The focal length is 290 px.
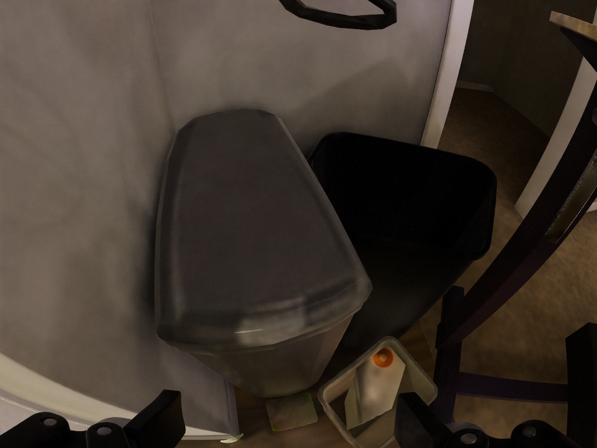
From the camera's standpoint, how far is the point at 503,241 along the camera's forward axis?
43.35 inches

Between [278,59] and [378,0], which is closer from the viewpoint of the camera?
[378,0]

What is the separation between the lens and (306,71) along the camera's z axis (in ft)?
1.75

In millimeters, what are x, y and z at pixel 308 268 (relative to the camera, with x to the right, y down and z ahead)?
(10, 45, 295)

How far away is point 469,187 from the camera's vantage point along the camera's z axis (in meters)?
0.61

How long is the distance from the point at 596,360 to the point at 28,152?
3.993 ft

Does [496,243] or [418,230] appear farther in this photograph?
[496,243]

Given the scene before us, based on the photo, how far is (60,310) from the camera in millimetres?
164

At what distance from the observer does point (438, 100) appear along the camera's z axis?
61.3cm

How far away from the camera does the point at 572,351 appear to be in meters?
0.59

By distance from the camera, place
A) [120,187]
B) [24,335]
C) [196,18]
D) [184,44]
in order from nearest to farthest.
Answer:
1. [24,335]
2. [120,187]
3. [196,18]
4. [184,44]

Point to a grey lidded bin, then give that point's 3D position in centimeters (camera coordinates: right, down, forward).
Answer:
[243, 257], at (-5.8, 3.5, 30.4)

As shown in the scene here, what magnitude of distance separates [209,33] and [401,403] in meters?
0.58

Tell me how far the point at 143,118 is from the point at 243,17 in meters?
0.26

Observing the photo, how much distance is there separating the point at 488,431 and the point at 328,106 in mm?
1031

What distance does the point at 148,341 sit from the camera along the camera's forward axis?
0.31 metres

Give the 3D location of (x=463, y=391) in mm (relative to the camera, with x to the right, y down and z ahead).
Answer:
(444, 451, 609)

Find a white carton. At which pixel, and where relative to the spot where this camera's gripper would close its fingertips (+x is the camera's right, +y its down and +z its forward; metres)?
(379, 387), offset (0.172, 0.259, 0.413)

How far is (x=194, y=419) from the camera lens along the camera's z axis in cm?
39.2
